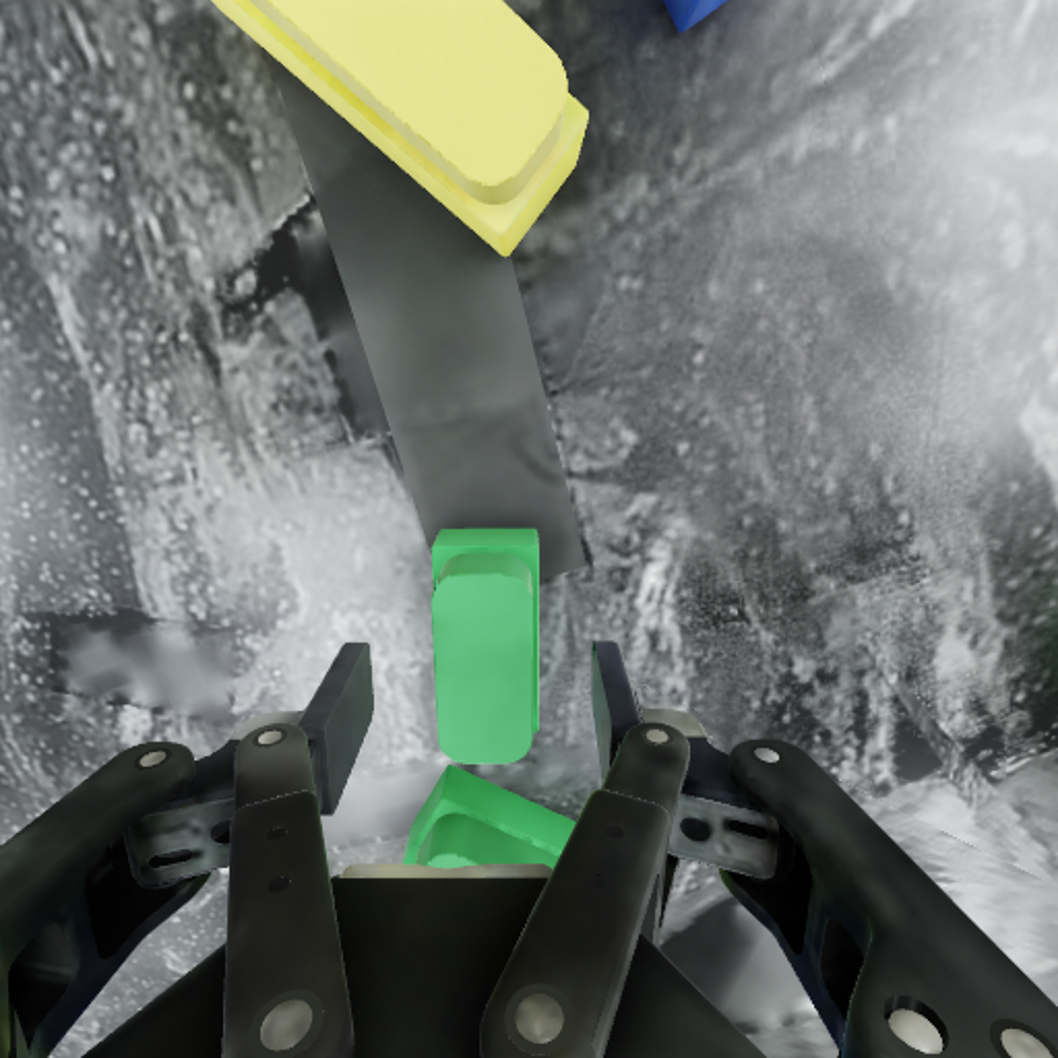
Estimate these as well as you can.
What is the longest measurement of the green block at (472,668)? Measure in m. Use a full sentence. The true length of the green block at (472,668), not its pixel size, is 0.068 m.
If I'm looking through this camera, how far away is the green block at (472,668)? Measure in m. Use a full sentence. From the lens, the green block at (472,668) is about 0.173 m away.
